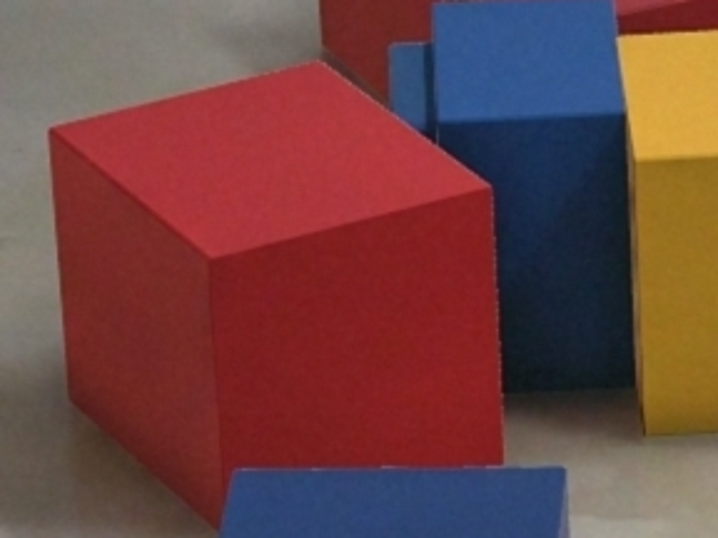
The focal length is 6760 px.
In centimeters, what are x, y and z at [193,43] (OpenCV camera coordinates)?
(-2.0, -2.7, 79.6)

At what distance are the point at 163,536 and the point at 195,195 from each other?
3.5 centimetres

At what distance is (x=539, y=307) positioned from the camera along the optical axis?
0.701 meters

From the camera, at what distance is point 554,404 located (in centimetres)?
70.4

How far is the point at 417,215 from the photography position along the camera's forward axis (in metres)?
0.676

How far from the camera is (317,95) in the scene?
2.300 ft

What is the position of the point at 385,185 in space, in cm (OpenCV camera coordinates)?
(0.3, -0.8, 68.0)

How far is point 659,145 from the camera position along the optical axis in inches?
26.92

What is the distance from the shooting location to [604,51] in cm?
70.6

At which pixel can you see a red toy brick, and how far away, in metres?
(193, 280), 0.671 metres

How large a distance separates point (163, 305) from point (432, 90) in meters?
0.044

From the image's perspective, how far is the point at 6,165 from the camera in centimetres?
76.7

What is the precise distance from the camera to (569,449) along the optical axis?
0.694 m
